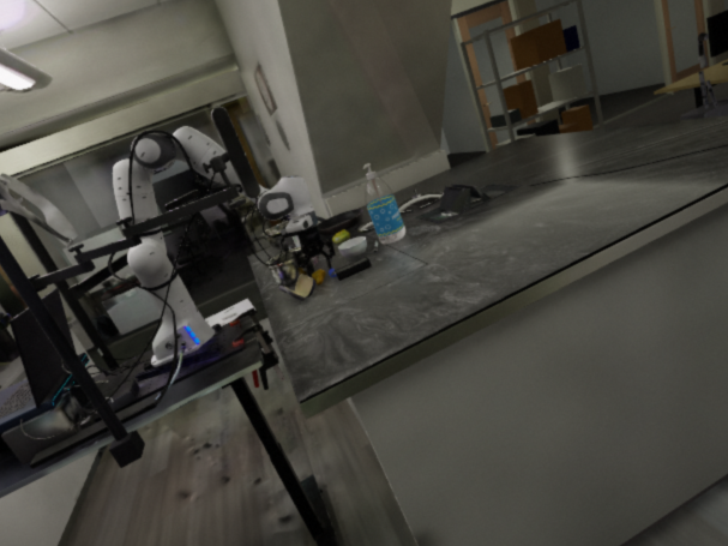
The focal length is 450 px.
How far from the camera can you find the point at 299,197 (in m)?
1.50

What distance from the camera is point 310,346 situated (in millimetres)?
1138

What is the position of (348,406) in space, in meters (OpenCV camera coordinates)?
(-0.094, 0.804, 2.731)

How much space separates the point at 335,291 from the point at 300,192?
347 mm

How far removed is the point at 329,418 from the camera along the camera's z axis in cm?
268.7

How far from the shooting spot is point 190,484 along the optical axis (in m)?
2.57

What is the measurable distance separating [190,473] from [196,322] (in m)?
1.61

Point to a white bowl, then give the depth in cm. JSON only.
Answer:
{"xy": [358, 249], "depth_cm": 169.0}

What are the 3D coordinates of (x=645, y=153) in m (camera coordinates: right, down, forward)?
(1.004, -0.427, 1.618)

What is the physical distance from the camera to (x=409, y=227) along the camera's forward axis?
6.024 feet

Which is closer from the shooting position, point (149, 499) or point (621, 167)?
point (621, 167)

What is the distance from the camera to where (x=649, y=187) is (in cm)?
130.2

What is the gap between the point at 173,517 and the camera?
236.3 cm

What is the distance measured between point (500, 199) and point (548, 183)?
0.18 meters

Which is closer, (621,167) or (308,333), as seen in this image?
(308,333)

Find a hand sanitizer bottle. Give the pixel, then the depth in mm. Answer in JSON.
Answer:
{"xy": [386, 222], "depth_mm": 1678}

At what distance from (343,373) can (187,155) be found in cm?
87.5

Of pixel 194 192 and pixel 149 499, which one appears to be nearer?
pixel 194 192

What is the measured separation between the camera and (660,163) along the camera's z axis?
1.46 metres
